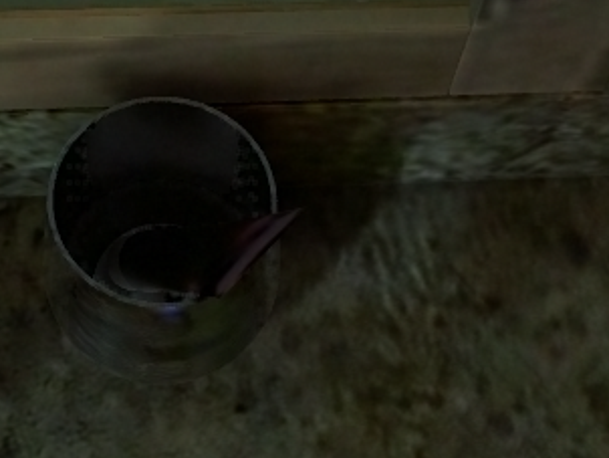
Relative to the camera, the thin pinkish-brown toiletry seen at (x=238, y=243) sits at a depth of 65 cm.
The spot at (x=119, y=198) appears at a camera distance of 76 cm.
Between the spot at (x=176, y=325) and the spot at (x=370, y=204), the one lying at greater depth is the spot at (x=370, y=204).
